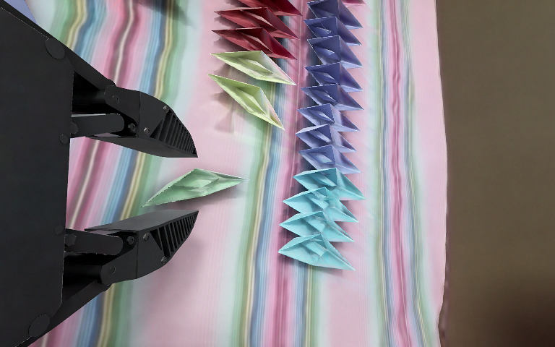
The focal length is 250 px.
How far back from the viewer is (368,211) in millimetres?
309

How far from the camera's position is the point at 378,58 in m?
0.363

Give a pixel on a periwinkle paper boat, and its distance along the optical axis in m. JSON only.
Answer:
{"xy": [340, 98], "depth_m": 0.305}

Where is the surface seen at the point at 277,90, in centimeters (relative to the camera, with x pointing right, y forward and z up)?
(0.0, 28.2, 9.2)

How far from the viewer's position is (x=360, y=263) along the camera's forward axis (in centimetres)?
29.1

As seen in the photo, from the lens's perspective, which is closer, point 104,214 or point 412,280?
point 104,214

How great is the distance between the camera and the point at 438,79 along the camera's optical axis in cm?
44.1

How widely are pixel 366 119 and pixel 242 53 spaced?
0.177 metres

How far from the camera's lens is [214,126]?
0.246 metres

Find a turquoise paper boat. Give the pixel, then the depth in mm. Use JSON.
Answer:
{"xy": [308, 249], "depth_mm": 263}

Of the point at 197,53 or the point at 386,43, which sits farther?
the point at 386,43

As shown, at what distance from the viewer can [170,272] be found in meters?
0.207

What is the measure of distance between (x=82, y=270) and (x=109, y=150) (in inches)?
5.23

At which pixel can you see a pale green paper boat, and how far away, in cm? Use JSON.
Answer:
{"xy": [254, 105], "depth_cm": 25.5}

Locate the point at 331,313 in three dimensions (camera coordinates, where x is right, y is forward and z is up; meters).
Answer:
(0.056, 0.265, -0.147)

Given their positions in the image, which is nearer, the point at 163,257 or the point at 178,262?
the point at 163,257

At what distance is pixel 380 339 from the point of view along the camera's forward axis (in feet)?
0.948

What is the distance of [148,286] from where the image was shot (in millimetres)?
199

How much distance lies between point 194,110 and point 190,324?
0.186m

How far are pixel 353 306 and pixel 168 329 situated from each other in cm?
18.9
